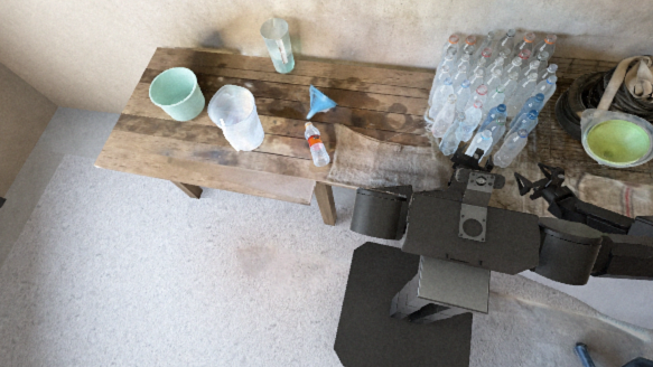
The camera is separated from the green container near 622,147 by 1.24 m.
The estimated depth of the clear bottle near 519,141 from the camera is 1.19 m.
Point 385,209 appears at a camera distance of 0.78 m.
The camera depth at the white plastic container near 227,109 is 1.43 m.
Point 621,106 lies at roughly 1.24 m from the camera.
The depth of the beige strap near 634,76 is 1.22 m.
In this photo, of point 124,144 and point 642,80, the more distant one is point 124,144.
